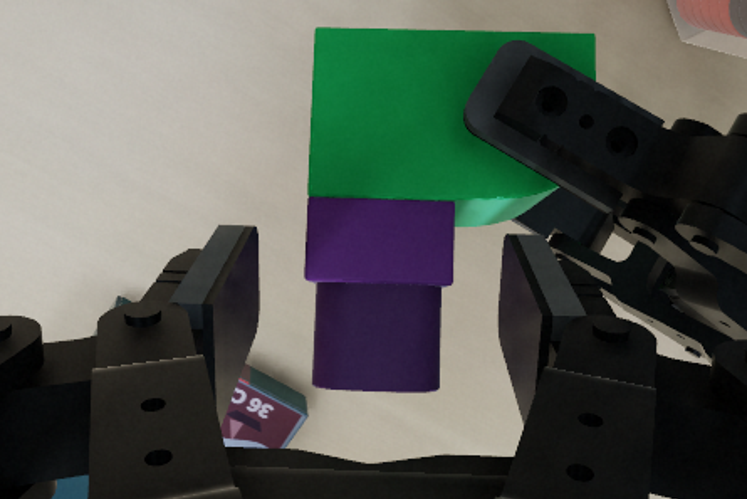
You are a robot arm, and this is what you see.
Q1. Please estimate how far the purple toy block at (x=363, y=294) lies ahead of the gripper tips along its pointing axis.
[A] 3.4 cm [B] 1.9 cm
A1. [B]

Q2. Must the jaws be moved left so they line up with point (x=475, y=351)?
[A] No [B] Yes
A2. [A]

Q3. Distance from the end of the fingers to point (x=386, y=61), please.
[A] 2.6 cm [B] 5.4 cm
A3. [B]

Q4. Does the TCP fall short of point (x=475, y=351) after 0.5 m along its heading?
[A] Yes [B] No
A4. [B]

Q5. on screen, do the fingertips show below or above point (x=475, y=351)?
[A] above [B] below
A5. [A]

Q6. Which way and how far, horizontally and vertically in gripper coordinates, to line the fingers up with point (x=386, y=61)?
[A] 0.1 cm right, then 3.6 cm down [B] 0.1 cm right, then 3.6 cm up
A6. [B]

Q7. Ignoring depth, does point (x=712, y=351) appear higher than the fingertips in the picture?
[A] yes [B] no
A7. [B]

